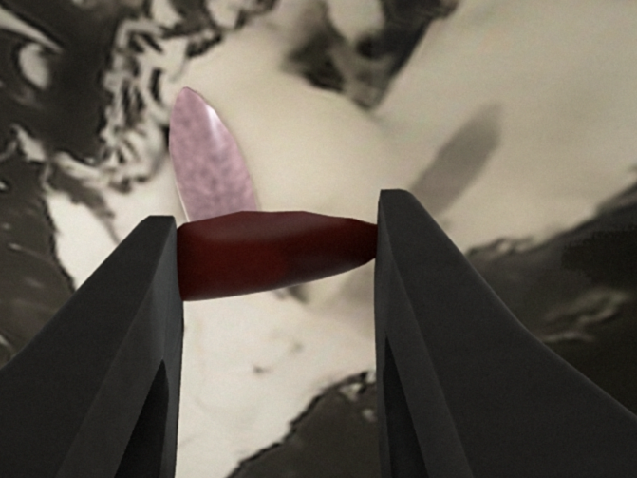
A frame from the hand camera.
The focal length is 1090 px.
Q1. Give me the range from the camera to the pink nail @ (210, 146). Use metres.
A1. 0.144

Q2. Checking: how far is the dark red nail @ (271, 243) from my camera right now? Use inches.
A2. 4.2

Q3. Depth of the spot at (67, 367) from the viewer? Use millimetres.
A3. 76

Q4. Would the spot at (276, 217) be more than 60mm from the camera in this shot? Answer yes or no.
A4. Yes

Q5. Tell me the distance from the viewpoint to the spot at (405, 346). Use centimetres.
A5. 8.4

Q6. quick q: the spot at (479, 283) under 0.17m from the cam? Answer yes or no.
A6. Yes

